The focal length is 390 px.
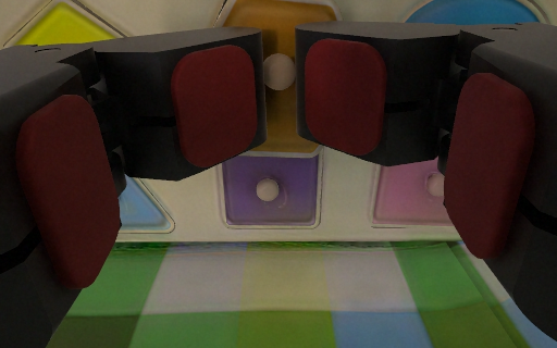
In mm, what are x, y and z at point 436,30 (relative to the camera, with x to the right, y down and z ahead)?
(46, -42, 113)

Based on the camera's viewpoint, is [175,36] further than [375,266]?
No

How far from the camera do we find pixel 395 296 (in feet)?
0.763

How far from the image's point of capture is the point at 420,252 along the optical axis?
0.866ft

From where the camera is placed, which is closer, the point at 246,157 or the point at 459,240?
the point at 246,157

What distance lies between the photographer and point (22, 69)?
79 mm

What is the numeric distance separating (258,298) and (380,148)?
0.137 m

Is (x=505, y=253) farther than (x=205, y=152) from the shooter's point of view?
No

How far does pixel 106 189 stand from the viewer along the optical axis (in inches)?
3.34

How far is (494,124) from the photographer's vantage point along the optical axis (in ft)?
0.228

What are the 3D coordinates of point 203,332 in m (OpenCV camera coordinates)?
(-0.038, 0.081, 0.199)

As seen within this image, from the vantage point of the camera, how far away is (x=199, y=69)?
10.7 cm

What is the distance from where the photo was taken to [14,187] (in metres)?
0.058

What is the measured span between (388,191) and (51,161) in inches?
7.88

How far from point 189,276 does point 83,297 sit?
0.060 meters

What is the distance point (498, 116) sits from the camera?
6.8 cm

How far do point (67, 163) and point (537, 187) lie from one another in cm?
7.9
